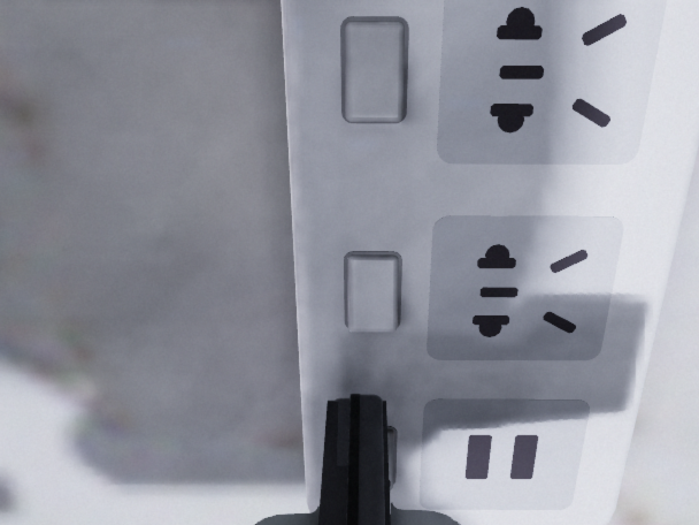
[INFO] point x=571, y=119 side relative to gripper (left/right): Right.
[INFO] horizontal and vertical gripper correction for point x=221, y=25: 2.7 cm to the left, then 7.0 cm up.
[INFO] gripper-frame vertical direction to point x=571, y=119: Up.
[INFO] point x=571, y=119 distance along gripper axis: 0.9 cm.
